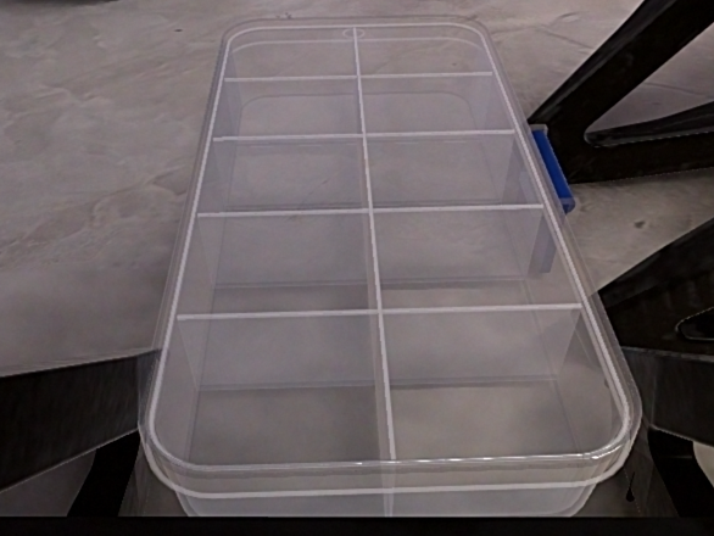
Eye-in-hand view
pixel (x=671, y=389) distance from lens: 3.3 inches
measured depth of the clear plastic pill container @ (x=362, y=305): 3.9 inches
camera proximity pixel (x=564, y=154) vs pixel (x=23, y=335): Pixel (x=23, y=335)
